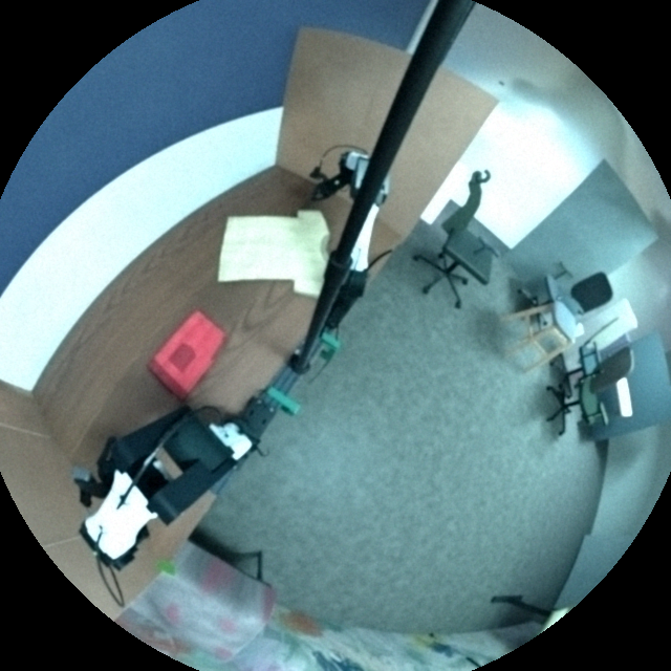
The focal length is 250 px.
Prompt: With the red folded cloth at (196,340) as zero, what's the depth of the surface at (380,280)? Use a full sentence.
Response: In this image, the surface at (380,280) is behind the red folded cloth at (196,340) by roughly 1.26 m.

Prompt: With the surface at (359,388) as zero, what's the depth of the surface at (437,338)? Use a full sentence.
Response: In this image, the surface at (437,338) is behind the surface at (359,388) by roughly 0.32 m.

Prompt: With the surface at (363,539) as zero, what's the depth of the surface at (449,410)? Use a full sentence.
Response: In this image, the surface at (449,410) is behind the surface at (363,539) by roughly 0.48 m.

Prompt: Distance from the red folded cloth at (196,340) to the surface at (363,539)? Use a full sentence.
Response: The estimated distance from the red folded cloth at (196,340) to the surface at (363,539) is 1.45 m.

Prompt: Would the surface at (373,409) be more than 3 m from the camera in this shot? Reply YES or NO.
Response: NO

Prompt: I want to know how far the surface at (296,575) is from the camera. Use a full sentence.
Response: The estimated depth of the surface at (296,575) from the camera is 0.98 m.

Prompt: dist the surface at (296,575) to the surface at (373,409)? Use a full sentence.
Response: The 3D distance between the surface at (296,575) and the surface at (373,409) comes to 1.19 m.

